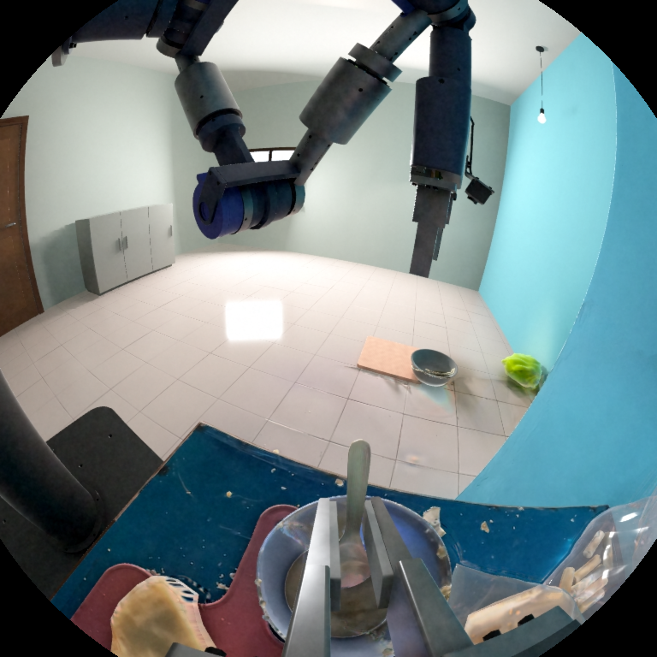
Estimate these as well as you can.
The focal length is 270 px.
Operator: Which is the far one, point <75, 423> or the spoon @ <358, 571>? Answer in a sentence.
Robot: Point <75, 423> is the farther one.
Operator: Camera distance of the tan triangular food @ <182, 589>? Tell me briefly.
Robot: About 0.088 meters from the camera.
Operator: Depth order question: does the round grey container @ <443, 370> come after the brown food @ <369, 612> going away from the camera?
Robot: yes
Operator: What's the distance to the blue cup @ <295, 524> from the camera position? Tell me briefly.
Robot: 0.120 meters.
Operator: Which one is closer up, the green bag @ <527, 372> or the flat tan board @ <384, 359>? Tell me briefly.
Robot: Should be the green bag.
